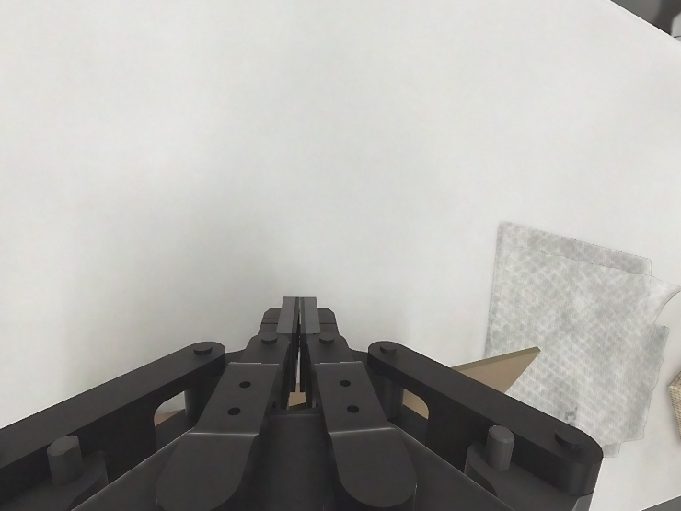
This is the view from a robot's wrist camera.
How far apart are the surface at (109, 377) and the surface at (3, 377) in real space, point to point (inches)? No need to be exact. 2 in
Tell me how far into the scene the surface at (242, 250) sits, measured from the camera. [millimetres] 247 mm
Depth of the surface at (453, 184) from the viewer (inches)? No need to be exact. 12 in
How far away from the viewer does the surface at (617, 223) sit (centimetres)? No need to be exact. 42 cm
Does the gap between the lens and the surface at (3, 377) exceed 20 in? no
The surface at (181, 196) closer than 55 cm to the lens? yes
